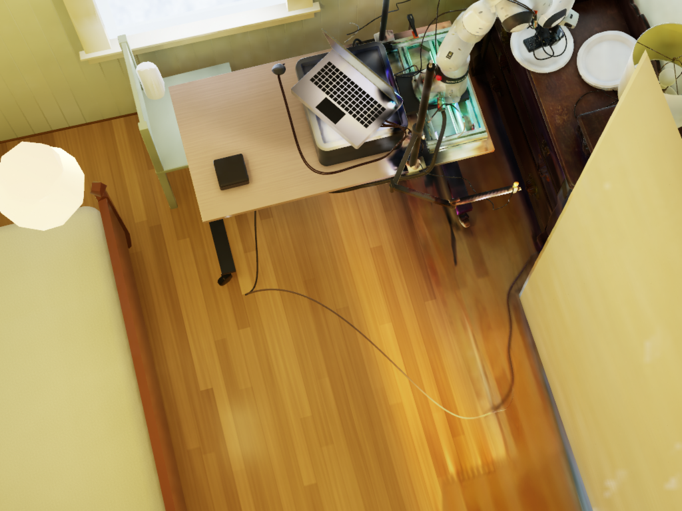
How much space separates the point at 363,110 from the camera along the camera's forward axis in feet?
14.44

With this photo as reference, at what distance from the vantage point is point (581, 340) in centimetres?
444.0

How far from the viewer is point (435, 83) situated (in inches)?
178.65

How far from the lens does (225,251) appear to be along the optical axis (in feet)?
17.00

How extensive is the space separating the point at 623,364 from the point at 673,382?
1.541ft

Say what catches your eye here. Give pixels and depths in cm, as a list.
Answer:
- small black box (238,174): 450.6 cm
- dark brown wooden furniture (497,82): 531.5 cm
- laptop (336,84): 443.5 cm

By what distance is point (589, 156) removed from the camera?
14.831ft

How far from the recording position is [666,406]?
3.65 meters

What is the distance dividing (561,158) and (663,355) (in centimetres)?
124.8

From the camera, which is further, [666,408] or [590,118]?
[590,118]

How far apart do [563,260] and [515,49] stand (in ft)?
3.02

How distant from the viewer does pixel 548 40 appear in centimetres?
446.8

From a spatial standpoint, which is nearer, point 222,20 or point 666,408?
point 666,408

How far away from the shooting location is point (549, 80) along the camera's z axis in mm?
4679

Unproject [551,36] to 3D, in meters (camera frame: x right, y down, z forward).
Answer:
(0.837, -0.874, 4.595)

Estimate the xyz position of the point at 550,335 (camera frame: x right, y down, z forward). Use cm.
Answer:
(88.5, 33.6, 487.2)

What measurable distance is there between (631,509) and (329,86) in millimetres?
1975

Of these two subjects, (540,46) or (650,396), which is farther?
(540,46)
